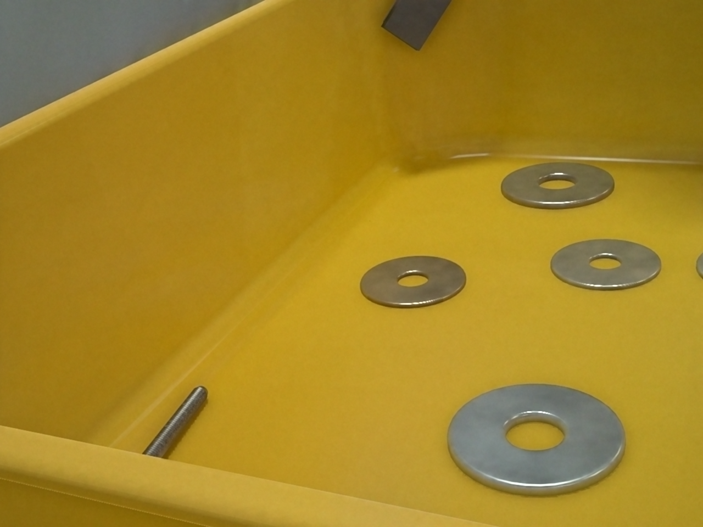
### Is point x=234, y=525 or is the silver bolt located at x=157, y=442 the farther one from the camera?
The silver bolt located at x=157, y=442.

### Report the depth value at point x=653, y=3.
26.9cm.

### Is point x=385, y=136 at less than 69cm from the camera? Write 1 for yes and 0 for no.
1

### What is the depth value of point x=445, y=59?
29.3cm.

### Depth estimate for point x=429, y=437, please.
17.7cm.

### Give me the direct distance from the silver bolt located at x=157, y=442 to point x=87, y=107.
6.2cm.

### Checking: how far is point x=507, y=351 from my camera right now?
20.0cm.

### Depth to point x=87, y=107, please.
18.1cm.

